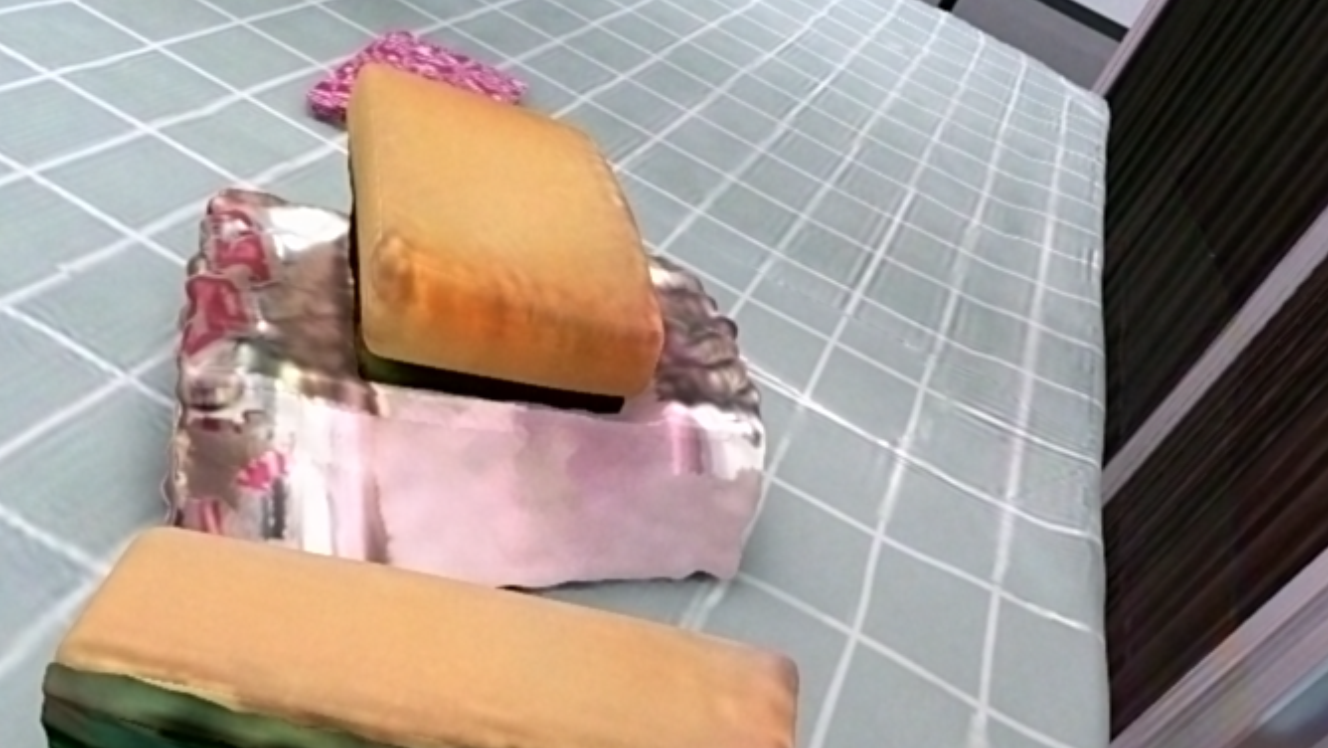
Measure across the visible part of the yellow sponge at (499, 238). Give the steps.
Actual size ≈ 7.3 cm
Opposite edges: (350, 221), (645, 256)
Apparent size = √((645 − 350)² + (256 − 221)²) = 297 px
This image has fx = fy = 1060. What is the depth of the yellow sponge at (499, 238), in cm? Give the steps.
Depth = focal length × actual size ÷ apparent size = 1060 × 7.3 ÷ 297 = 26.1 cm
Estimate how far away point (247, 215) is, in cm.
26.9
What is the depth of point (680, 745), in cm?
15.7
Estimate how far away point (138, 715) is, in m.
0.138
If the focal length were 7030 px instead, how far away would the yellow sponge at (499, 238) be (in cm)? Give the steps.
Depth = focal length × actual size ÷ apparent size = 7030 × 7.3 ÷ 297 = 172.8 cm
